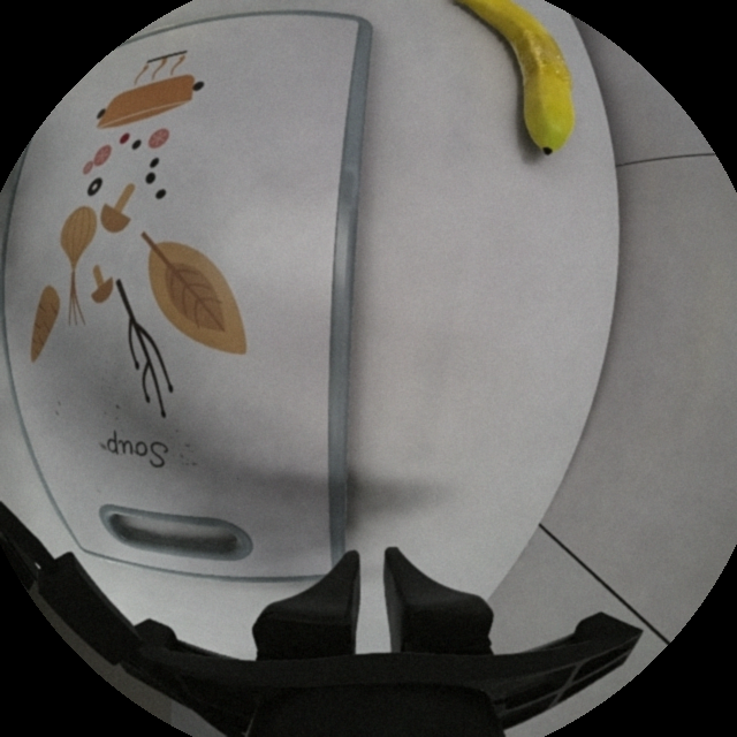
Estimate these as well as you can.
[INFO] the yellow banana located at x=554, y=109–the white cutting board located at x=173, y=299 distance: 0.229 m
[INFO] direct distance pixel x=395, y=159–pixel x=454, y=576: 0.328 m
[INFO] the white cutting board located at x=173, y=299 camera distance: 0.095 m
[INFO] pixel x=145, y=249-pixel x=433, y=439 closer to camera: Pixel x=145, y=249
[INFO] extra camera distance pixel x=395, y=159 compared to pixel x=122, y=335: 0.021 m
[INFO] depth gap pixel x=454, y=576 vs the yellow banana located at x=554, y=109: 0.123 m
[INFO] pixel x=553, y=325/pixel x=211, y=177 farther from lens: Pixel x=553, y=325
